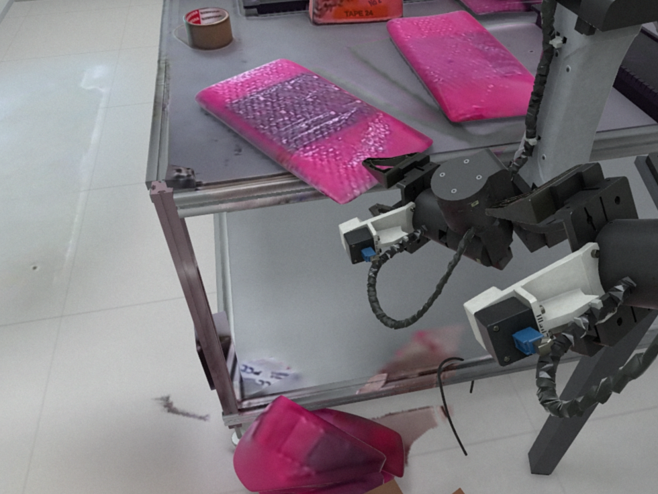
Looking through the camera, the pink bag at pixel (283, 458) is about one hundred fifteen centimetres away.
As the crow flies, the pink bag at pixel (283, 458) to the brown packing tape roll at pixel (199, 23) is ninety-three centimetres.
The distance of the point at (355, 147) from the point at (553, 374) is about fifty-two centimetres.
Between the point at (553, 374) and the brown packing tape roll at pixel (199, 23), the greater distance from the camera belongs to the brown packing tape roll at pixel (199, 23).
